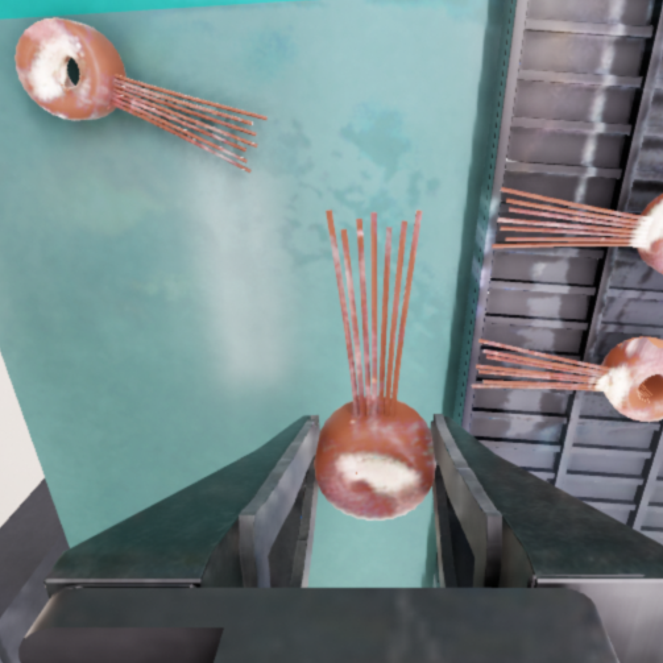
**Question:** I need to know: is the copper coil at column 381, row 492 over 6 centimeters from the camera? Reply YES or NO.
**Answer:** YES.

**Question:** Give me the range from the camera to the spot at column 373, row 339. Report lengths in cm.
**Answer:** Approximately 12.1 centimeters.

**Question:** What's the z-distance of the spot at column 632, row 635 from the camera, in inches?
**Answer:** Approximately 2.6 inches.

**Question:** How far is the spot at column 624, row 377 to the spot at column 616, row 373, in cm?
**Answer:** Approximately 0.3 centimeters.

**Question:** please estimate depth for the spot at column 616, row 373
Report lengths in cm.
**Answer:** Approximately 18.3 centimeters.

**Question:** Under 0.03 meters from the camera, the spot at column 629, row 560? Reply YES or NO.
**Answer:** NO.

